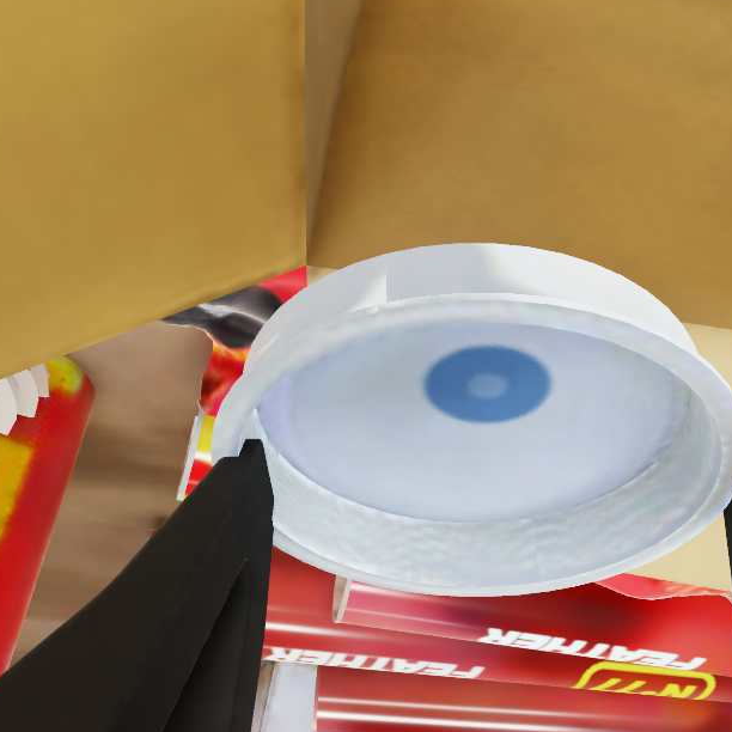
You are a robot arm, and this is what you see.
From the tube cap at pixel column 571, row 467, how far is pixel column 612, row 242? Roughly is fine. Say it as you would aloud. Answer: Eight centimetres.
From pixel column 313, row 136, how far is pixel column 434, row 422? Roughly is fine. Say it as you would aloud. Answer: Seven centimetres.
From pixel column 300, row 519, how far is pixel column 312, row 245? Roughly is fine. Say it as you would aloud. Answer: Seven centimetres.
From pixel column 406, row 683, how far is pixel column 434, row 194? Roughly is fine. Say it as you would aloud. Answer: Forty-seven centimetres.
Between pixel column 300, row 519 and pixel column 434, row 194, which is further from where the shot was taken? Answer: Pixel column 434, row 194.
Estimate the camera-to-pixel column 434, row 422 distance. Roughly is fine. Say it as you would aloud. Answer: Thirteen centimetres.
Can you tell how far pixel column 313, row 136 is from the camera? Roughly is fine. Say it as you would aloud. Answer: Seventeen centimetres.
